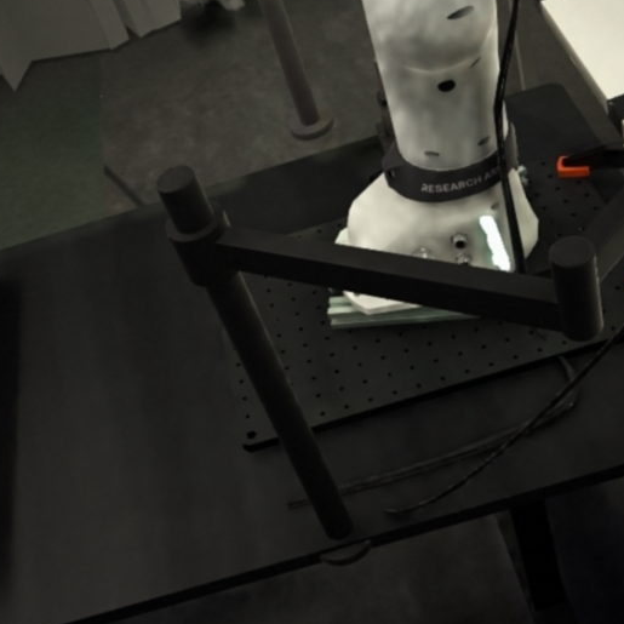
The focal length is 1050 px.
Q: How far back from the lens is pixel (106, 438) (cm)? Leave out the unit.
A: 113.0
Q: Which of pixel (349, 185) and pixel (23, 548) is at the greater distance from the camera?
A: pixel (349, 185)
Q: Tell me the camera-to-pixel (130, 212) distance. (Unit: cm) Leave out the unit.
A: 140.4
